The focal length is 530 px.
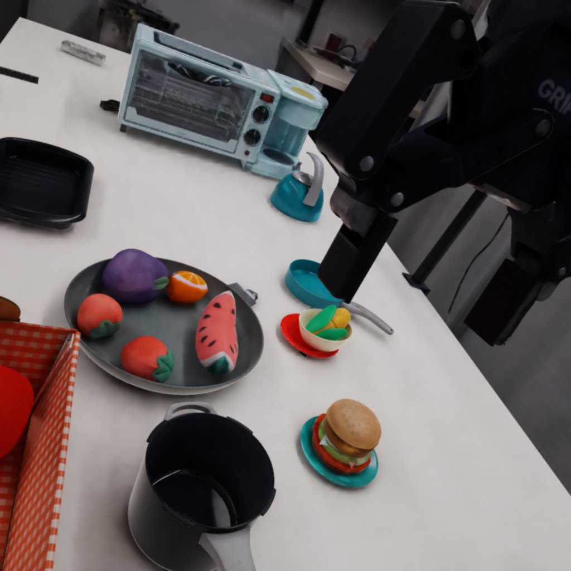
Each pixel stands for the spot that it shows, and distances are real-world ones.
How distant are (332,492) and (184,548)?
20.8cm

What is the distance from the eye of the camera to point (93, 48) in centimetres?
161.8

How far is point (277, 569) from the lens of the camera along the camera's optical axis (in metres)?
0.481

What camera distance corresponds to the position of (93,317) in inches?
23.37

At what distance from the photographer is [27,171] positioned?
868mm

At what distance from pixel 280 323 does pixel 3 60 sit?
39.22 inches

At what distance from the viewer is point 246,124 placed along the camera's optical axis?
1184mm

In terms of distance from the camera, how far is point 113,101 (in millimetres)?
1273

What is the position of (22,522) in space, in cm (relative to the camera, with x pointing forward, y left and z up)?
(39.2, 19.6, -17.6)

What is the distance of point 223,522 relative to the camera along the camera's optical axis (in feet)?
1.628

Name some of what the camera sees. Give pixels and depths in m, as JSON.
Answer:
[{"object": "toy hamburger", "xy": [354, 429], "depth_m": 0.577}, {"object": "red watermelon slice", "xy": [213, 335], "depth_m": 0.632}, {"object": "black pot", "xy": [223, 494], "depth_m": 0.519}, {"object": "small teal plate", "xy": [342, 480], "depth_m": 0.585}, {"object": "teal kettle", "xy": [285, 192], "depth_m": 1.133}, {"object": "black baking tray", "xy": [57, 193], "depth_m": 0.853}]

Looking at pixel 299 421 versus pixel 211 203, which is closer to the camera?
pixel 299 421

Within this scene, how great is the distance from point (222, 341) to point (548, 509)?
485 mm

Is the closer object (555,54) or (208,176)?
(555,54)

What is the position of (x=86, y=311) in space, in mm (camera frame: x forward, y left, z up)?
(596, 226, -29)

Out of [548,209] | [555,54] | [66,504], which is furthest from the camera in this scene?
[66,504]

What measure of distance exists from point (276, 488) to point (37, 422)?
9.66 inches

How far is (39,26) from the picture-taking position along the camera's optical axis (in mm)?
1582
